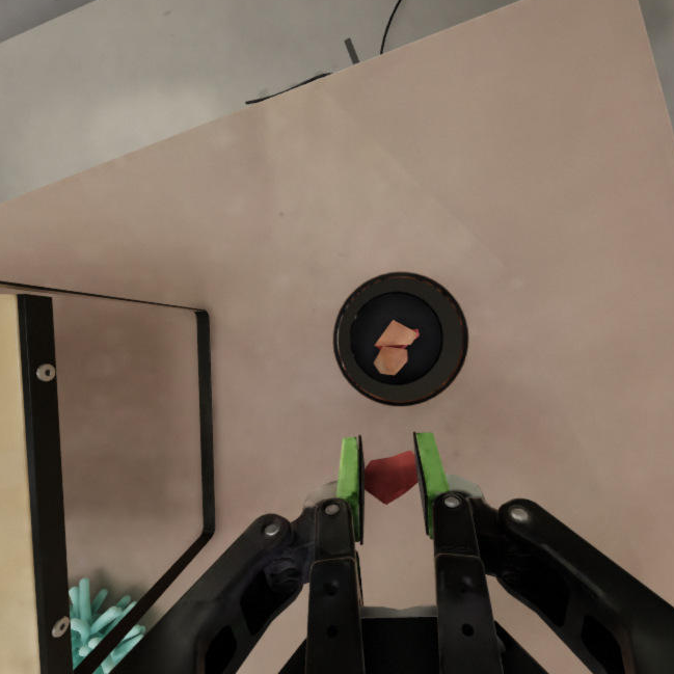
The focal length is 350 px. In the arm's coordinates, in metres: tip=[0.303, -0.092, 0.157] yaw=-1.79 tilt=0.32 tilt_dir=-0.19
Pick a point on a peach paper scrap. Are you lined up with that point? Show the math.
Peach paper scrap: at (399, 330)
Going straight down, the gripper lands at: (388, 397)
Offset right in the picture ≈ 0.014 m
Offset up in the picture ≈ 0.056 m
Picture right, in the arm's axes = (cos(yaw), sin(yaw)) = (cos(-1.79), sin(-1.79)) = (-0.217, -0.976)
Picture up, in the arm's axes = (-sin(yaw), cos(yaw)) = (0.976, -0.217)
Move = offset right × picture right + offset up × picture up = 0.014 × (-0.217, -0.976) + 0.056 × (0.976, -0.217) = (0.052, -0.026) m
Target = tip + move = (0.303, -0.092) + (0.052, -0.026) = (0.355, -0.118) m
Distance to move = √(0.052² + (-0.026)²) = 0.058 m
Lined up (within 0.02 m)? 0.058 ≥ 0.02, so no
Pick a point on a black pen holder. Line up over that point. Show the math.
Black pen holder: at (403, 302)
Going straight down, the gripper lands at: (388, 397)
Offset right in the picture ≈ 0.019 m
Offset up in the picture ≈ 0.080 m
Picture right, in the arm's axes = (cos(yaw), sin(yaw)) = (cos(-1.79), sin(-1.79)) = (-0.217, -0.976)
Picture up, in the arm's axes = (-sin(yaw), cos(yaw)) = (0.976, -0.217)
Move = offset right × picture right + offset up × picture up = 0.019 × (-0.217, -0.976) + 0.080 × (0.976, -0.217) = (0.074, -0.036) m
Target = tip + move = (0.303, -0.092) + (0.074, -0.036) = (0.377, -0.128) m
Distance to move = √(0.074² + (-0.036)²) = 0.082 m
Lined up before the move (within 0.02 m)? 0.082 ≥ 0.02, so no
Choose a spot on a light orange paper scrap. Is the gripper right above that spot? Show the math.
Light orange paper scrap: at (392, 357)
Going straight down, the gripper lands at: (388, 397)
Offset right in the picture ≈ 0.006 m
Offset up in the picture ≈ 0.035 m
Picture right, in the arm's axes = (cos(yaw), sin(yaw)) = (cos(-1.79), sin(-1.79)) = (-0.217, -0.976)
Picture up, in the arm's axes = (-sin(yaw), cos(yaw)) = (0.976, -0.217)
Move = offset right × picture right + offset up × picture up = 0.006 × (-0.217, -0.976) + 0.035 × (0.976, -0.217) = (0.033, -0.013) m
Target = tip + move = (0.303, -0.092) + (0.033, -0.013) = (0.336, -0.105) m
Distance to move = √(0.033² + (-0.013)²) = 0.035 m
Lined up (within 0.02 m)? 0.035 ≥ 0.02, so no
